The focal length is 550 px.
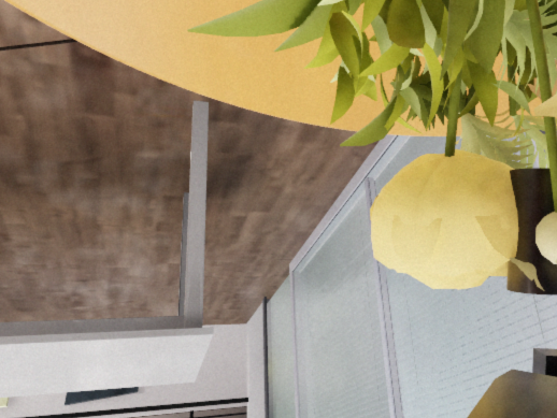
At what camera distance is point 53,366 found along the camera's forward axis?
172.1cm

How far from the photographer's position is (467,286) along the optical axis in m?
0.126

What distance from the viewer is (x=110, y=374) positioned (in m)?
1.899

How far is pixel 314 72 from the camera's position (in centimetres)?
54.2

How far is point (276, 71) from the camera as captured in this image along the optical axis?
0.541m

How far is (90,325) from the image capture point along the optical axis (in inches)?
59.91

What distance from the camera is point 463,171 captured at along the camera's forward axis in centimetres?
12.4

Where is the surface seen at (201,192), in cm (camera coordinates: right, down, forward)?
(-19.5, -5.4, 171.2)

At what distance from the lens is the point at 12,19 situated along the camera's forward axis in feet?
5.066

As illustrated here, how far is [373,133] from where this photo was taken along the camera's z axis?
12.1 centimetres
